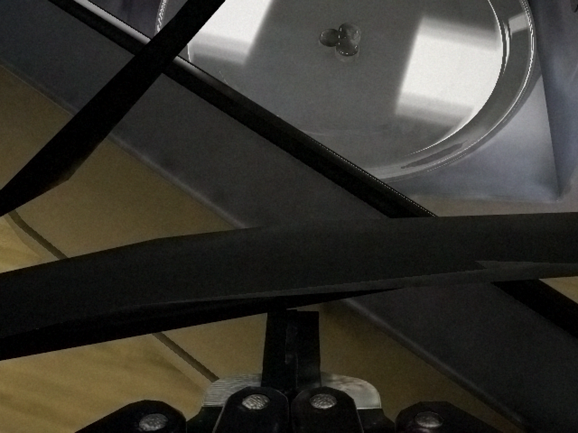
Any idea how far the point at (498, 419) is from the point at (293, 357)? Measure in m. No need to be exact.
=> 0.04 metres.
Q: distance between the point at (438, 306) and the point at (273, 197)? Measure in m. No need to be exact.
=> 0.05 metres.
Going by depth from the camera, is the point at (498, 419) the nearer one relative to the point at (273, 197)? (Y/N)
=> Y.
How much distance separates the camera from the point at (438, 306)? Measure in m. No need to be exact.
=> 0.16 metres.
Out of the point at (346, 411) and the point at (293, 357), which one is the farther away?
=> The point at (293, 357).
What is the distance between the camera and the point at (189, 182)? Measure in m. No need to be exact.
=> 0.18 metres.
